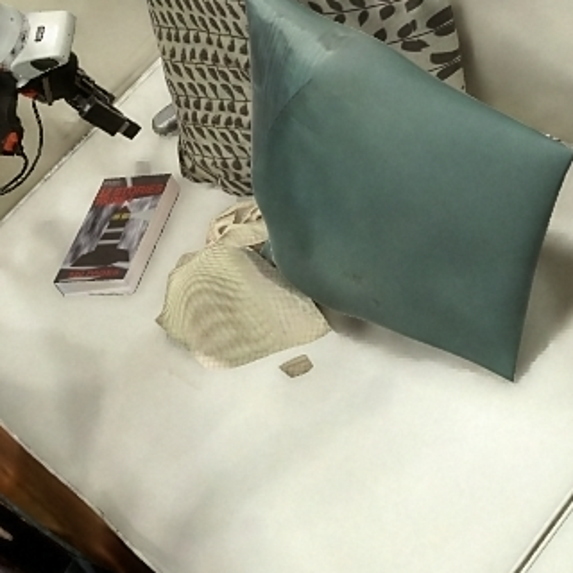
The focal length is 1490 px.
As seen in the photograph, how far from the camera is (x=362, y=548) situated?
1508mm

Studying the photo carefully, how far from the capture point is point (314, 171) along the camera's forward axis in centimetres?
149.1

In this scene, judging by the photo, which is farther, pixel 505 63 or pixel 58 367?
pixel 58 367

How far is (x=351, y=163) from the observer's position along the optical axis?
4.790 ft

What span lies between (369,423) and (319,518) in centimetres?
11.1

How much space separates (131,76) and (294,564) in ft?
2.749

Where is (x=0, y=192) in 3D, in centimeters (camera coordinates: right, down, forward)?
(-32.8, -11.0, 175.4)

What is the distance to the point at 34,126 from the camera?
2058mm

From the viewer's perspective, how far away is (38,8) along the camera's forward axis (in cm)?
203.4

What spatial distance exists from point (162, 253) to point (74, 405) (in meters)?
0.217

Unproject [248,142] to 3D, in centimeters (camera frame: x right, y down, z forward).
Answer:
(-4.6, -17.0, 176.0)

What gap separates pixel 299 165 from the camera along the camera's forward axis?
1502 mm

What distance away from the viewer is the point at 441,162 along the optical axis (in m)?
1.421

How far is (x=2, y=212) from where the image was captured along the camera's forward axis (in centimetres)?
205.9
